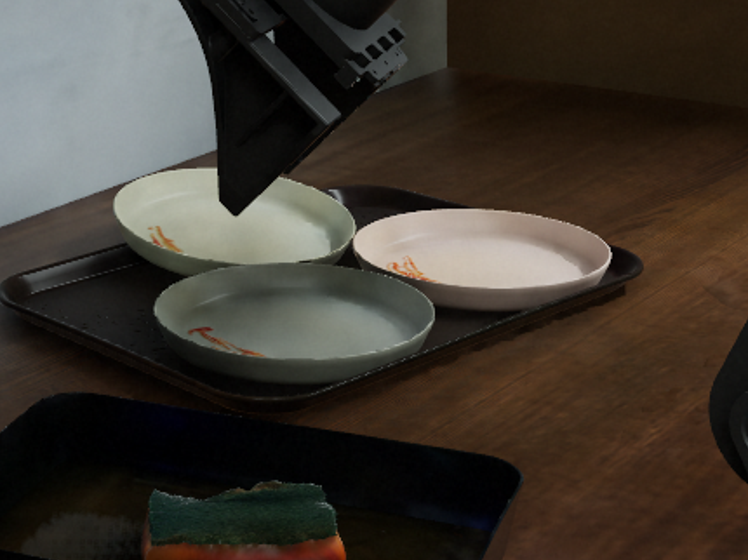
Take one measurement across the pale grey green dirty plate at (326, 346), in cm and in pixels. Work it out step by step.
Actual size: about 18.1 cm
Opposite edges: (158, 323), (433, 323)
Apparent size = 433 - 158 = 275 px
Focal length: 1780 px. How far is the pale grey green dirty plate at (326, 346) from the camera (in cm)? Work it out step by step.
Distance from the camera = focal length * actual size / apparent size = 1780 * 18.1 / 275 = 117.2 cm
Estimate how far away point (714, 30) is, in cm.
180.4
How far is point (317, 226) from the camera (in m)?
1.393
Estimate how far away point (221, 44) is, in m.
0.822
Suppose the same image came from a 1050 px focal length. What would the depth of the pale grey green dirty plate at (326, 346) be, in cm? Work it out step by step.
Distance from the camera = focal length * actual size / apparent size = 1050 * 18.1 / 275 = 69.1 cm
